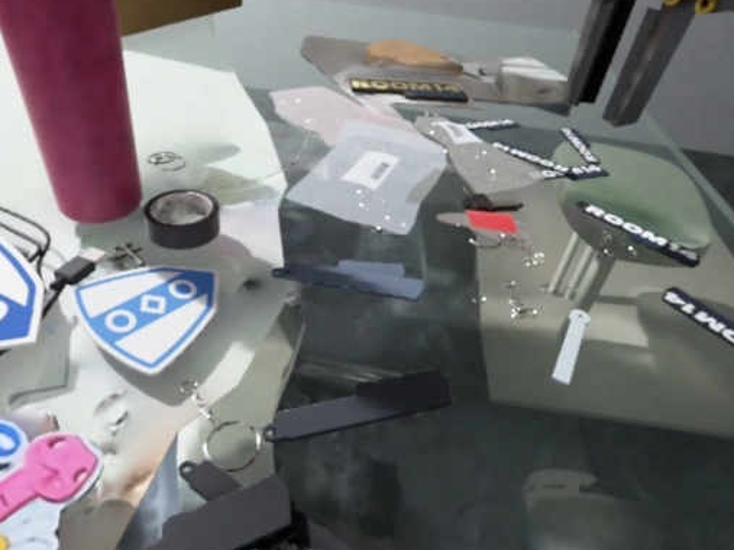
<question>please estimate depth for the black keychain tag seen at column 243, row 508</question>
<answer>19.3 cm.</answer>
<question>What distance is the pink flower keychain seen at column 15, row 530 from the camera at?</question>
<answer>17.7 cm.</answer>
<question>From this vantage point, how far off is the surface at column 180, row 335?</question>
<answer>27.2 cm.</answer>
